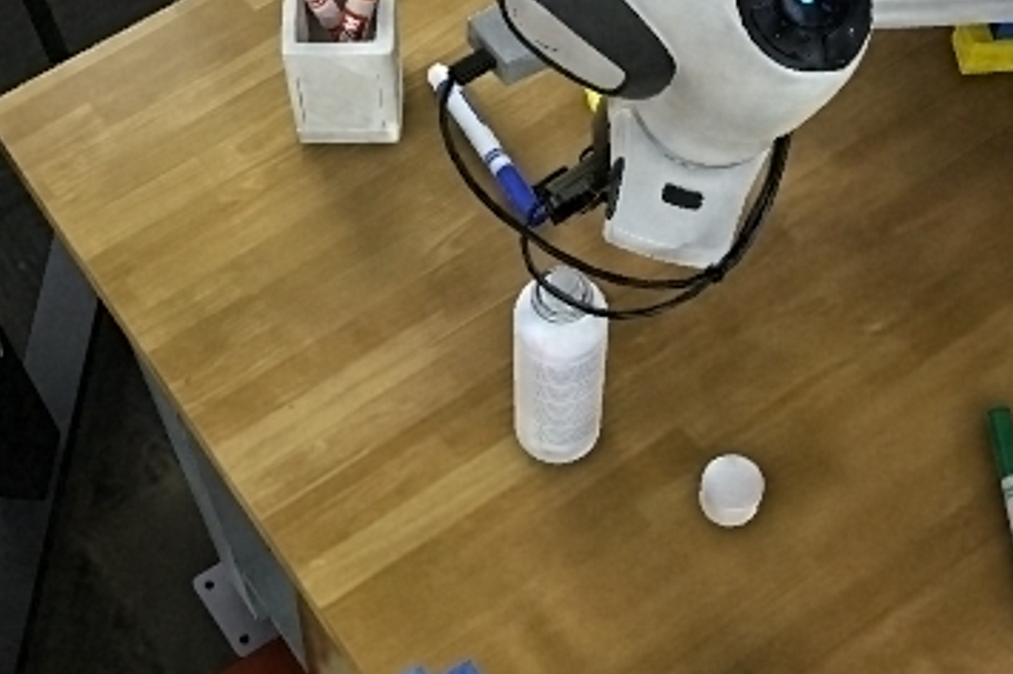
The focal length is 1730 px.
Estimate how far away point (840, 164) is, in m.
1.112
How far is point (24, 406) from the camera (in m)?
1.673
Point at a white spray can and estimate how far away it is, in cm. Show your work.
Pixel: (546, 426)
Edges: (513, 371), (604, 371)
Size in pixels = 604 − 513 = 91 px
Physical size ≈ 4.9 cm
Distance = focal length × physical size ÷ size in pixels = 1730 × 4.9 ÷ 91 = 93.2 cm
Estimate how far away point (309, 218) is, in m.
1.109
